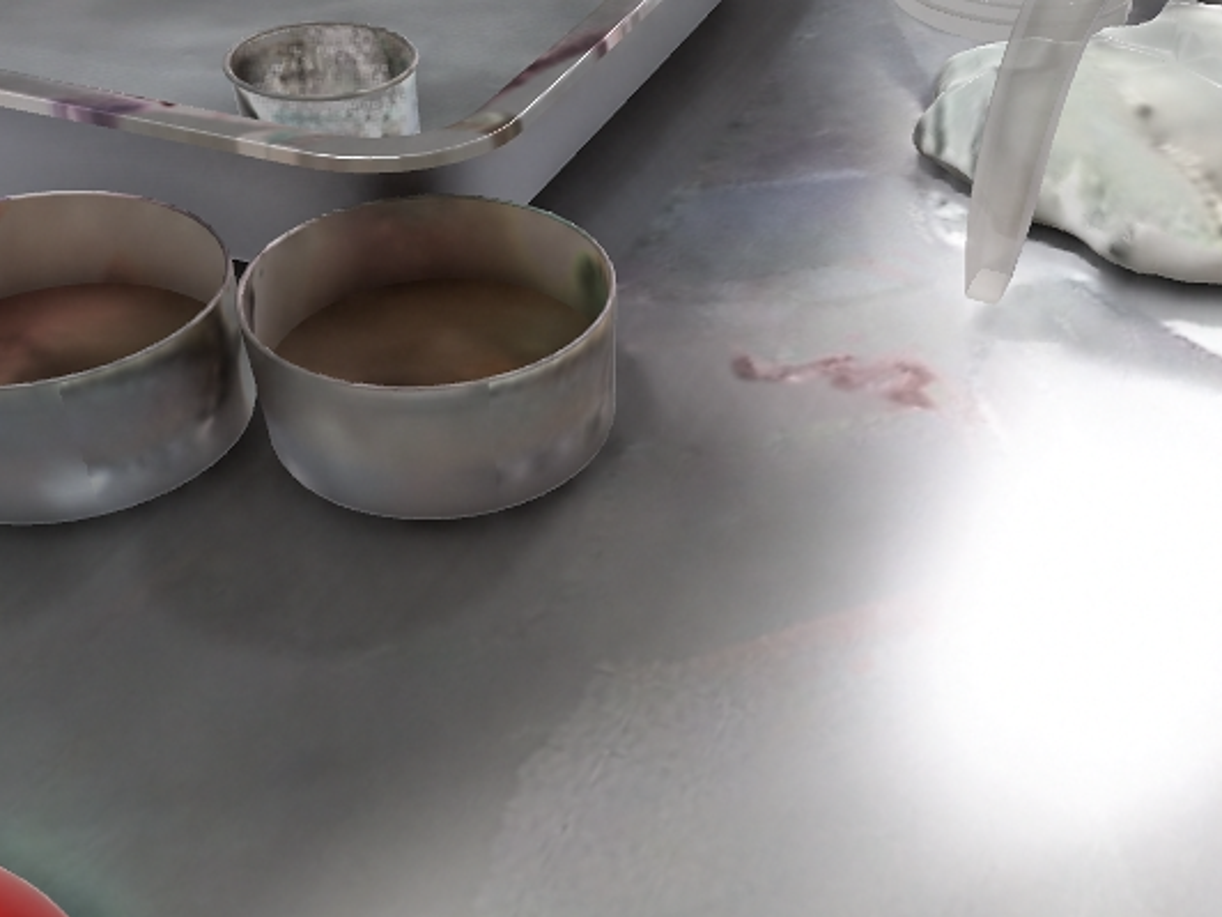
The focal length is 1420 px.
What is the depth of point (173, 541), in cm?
24.1
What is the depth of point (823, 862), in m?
0.201
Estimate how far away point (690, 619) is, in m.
0.235
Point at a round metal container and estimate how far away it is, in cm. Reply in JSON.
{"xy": [393, 389], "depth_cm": 22.8}
